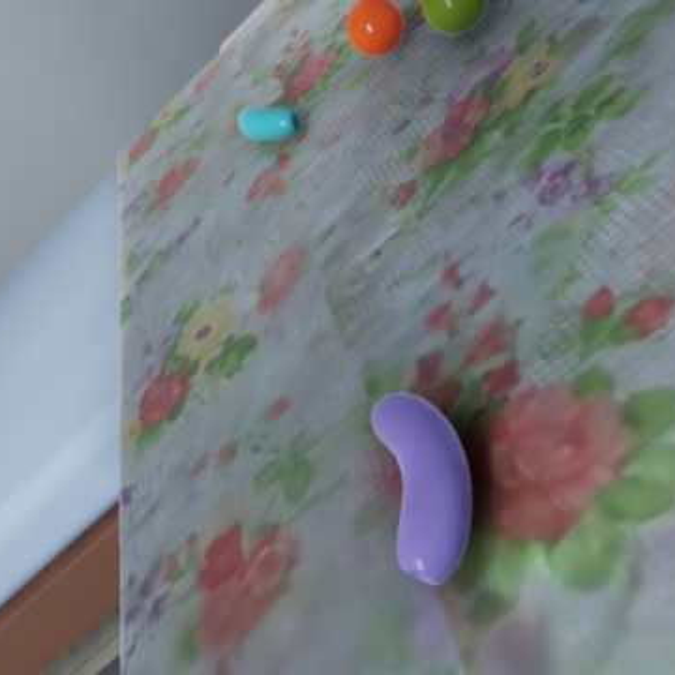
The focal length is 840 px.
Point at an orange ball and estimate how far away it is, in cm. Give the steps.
Position in the image: (381, 27)
Opposite edges: (346, 28), (405, 28)
Span in the image = 405 - 346 = 59 px
Real span: about 3.3 cm
Depth = focal length * real span / span in the image = 840 * 3.3 / 59 = 47.0 cm
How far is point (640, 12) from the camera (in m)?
0.33
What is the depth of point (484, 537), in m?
0.23
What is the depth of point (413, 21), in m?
0.49
